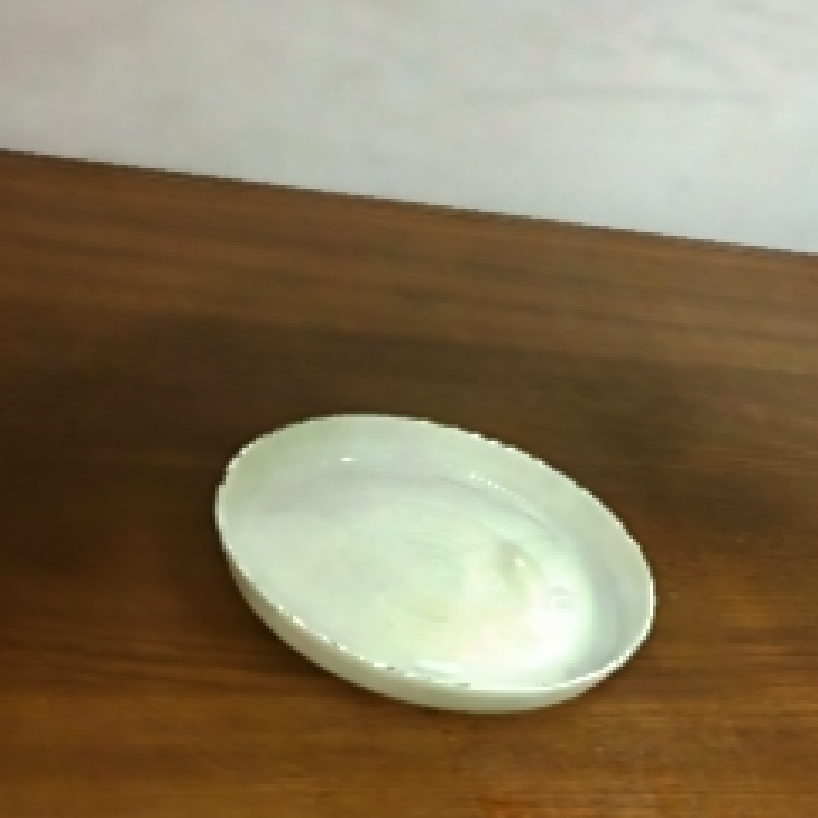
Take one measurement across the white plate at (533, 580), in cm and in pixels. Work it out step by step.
True size: about 18.3 cm
Edge pixels: (219, 495), (642, 636)
Apparent size = sqrt((642 - 219)^2 + (636 - 495)^2) = 446 px
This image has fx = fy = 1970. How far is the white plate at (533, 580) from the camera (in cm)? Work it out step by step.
Depth = focal length * true size / apparent size = 1970 * 18.3 / 446 = 80.8 cm
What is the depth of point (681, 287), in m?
1.132
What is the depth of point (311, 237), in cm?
103.9
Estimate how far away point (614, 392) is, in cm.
100.9
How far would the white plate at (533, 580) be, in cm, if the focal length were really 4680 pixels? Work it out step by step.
Depth = focal length * true size / apparent size = 4680 * 18.3 / 446 = 192.0 cm
